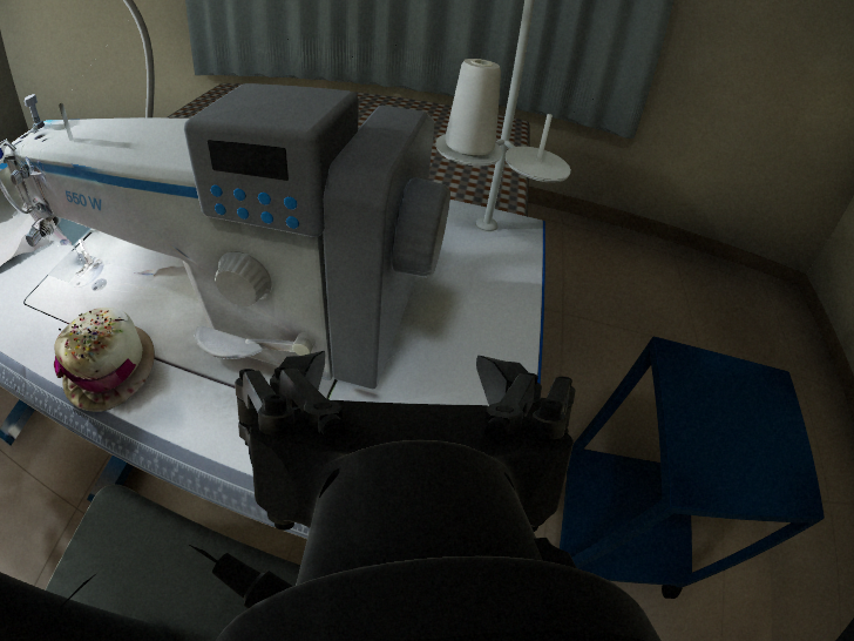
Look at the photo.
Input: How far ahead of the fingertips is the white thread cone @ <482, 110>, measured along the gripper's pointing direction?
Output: Approx. 25.5 centimeters.
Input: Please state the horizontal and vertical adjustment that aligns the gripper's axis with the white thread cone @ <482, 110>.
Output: Right 9.6 centimeters, then up 19.7 centimeters.
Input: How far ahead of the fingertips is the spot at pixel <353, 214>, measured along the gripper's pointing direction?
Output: Approx. 7.2 centimeters.
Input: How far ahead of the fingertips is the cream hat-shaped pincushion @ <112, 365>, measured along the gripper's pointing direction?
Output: Approx. 15.3 centimeters.
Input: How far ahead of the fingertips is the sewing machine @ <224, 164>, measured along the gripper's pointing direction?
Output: Approx. 6.5 centimeters.
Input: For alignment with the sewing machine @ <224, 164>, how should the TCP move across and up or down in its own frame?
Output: Left 11.7 centimeters, then up 11.2 centimeters.
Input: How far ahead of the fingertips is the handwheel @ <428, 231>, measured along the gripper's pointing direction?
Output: Approx. 9.4 centimeters.
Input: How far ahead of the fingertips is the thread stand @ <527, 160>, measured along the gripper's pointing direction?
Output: Approx. 29.8 centimeters.
